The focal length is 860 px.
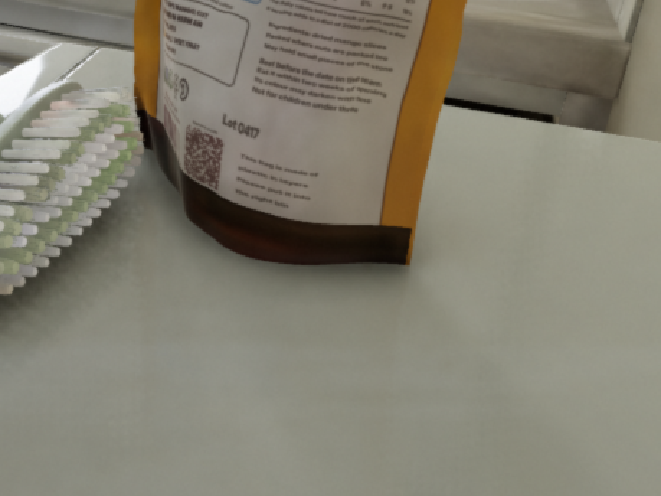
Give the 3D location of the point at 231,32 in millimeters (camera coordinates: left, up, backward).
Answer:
(33, 71, -278)

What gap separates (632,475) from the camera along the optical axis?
0.778 ft

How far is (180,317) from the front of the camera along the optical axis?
269 mm

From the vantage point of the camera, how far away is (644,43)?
802 mm

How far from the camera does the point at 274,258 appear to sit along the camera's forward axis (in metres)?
0.296

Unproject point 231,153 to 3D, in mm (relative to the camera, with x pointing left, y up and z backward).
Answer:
(33, 32, -287)

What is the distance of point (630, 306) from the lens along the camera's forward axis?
0.299m

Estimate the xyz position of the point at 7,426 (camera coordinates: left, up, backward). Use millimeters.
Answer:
(82, -44, -228)

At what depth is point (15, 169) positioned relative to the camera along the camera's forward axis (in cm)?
26.8

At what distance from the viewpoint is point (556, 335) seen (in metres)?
0.282

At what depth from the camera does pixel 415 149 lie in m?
0.281

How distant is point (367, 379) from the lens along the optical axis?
25.5cm
